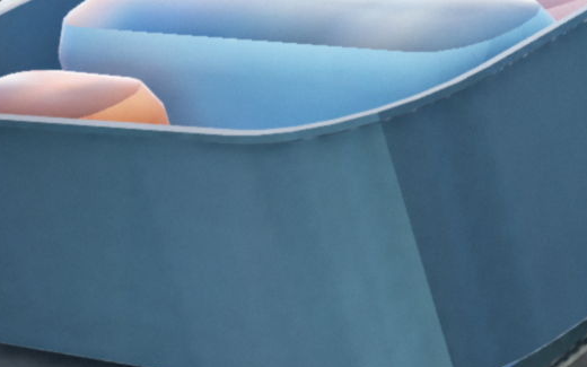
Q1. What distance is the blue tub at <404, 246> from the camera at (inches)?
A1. 25.4

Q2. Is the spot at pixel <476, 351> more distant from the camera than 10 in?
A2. yep

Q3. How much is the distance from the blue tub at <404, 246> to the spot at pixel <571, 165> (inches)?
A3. 1.8

